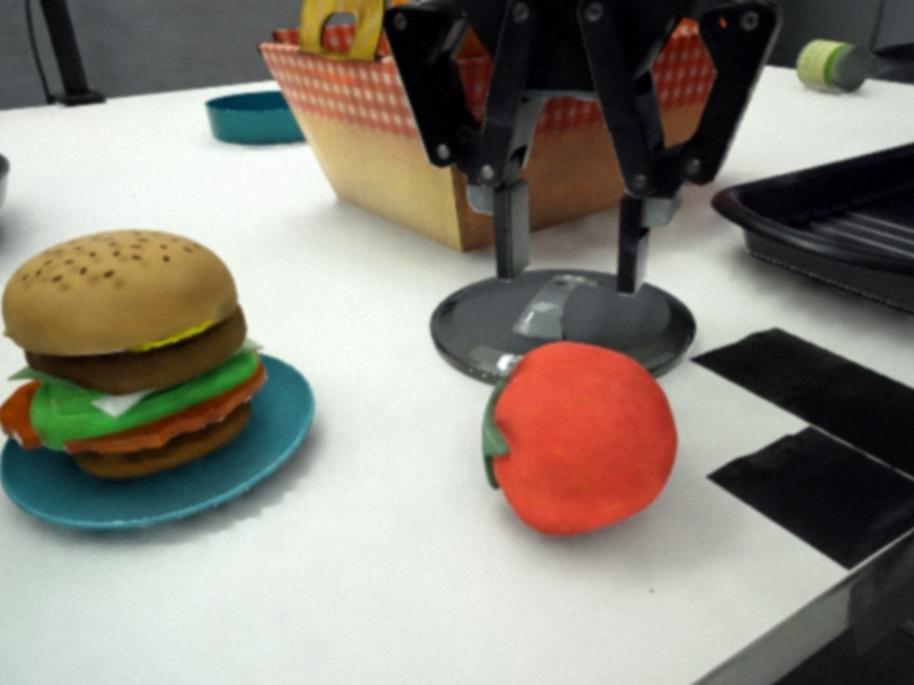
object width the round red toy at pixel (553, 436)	2.1 inches
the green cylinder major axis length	2.9 inches
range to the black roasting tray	17.3 inches
